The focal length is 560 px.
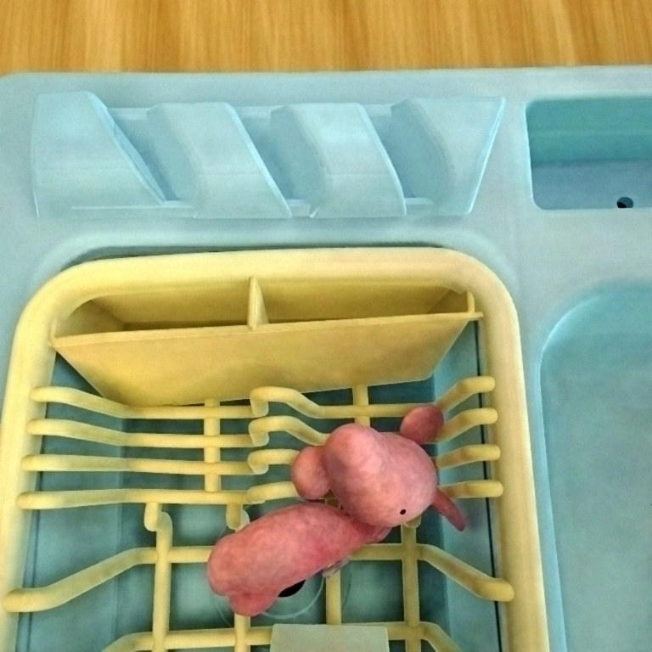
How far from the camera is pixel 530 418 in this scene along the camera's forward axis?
0.474 feet

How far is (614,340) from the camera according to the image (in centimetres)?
19.1

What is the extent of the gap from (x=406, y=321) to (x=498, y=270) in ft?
0.102

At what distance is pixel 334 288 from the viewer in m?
0.155

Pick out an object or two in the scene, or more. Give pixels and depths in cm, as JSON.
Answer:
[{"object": "pink toy animal", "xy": [397, 479], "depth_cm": 14.2}, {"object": "yellow dish rack", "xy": [148, 321], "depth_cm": 18.3}]

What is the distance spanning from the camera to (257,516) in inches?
7.54

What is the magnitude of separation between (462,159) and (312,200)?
0.040m

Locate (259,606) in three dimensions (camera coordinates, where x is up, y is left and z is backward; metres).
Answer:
(-0.075, 0.018, -0.150)

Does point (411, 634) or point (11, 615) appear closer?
point (11, 615)

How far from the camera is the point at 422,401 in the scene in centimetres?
19.8

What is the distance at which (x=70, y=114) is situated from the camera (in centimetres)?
14.1

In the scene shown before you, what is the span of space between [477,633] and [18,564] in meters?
0.119

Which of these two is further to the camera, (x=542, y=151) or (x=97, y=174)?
(x=542, y=151)

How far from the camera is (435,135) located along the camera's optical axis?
5.47 inches

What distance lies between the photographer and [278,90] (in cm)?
16.4

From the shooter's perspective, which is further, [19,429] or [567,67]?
[567,67]

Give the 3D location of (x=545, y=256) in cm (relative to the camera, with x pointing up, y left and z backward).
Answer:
(1.9, -6.0, -15.3)
